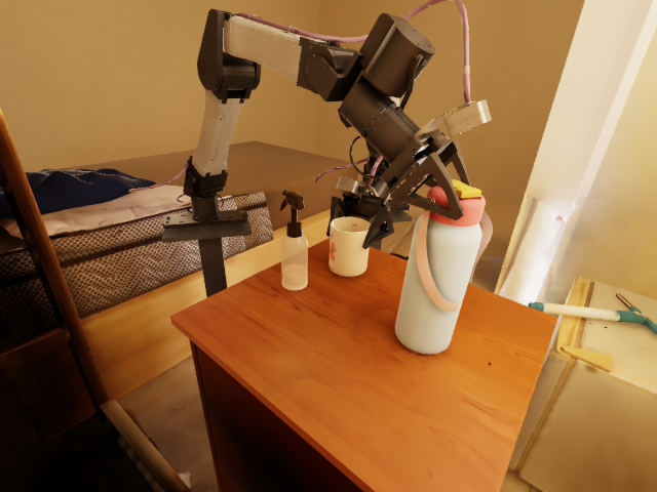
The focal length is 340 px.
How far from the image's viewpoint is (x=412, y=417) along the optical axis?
1.329 feet

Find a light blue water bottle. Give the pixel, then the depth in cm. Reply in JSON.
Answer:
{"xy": [440, 285], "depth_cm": 43.7}

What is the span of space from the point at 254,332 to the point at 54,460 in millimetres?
959

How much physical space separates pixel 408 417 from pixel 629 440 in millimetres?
714

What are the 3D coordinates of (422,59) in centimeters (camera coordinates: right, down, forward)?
(10.3, -20.4, 36.8)

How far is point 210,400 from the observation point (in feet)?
1.946

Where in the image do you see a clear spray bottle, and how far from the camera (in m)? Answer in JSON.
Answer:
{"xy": [291, 253], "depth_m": 0.597}

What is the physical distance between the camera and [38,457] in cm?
99.1

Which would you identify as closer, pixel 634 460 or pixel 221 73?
pixel 221 73

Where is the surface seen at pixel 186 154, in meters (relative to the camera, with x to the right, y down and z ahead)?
(-0.837, -0.541, 1.985)

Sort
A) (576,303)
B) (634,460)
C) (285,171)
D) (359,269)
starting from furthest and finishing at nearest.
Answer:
(285,171)
(576,303)
(634,460)
(359,269)

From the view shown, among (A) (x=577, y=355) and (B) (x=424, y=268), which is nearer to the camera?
(B) (x=424, y=268)

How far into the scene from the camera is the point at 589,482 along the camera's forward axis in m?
0.846

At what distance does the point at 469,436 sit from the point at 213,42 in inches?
26.27

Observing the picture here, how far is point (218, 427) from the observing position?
2.030 feet

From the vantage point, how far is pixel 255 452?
1.771 feet

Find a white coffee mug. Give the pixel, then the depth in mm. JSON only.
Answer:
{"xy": [346, 238], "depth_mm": 641}

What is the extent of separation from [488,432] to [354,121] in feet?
1.339

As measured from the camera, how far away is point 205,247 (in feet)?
2.850

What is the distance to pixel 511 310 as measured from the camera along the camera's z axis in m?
0.604
